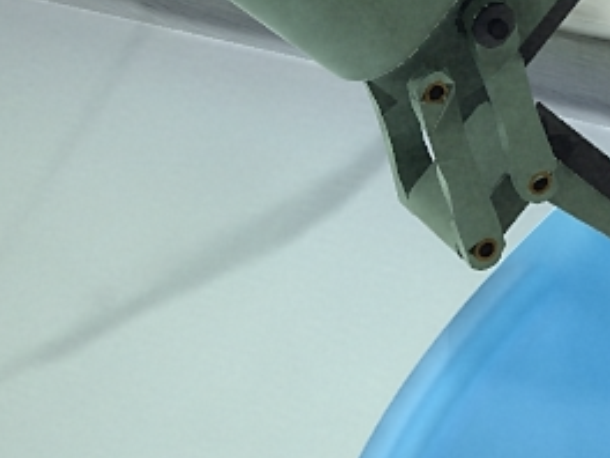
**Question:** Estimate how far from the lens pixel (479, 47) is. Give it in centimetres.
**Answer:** Approx. 84 centimeters.

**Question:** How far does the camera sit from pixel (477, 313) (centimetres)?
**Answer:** Approx. 124 centimeters.

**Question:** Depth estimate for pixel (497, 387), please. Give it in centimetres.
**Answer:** Approx. 124 centimeters.

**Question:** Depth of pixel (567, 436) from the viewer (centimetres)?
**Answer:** Approx. 126 centimeters.

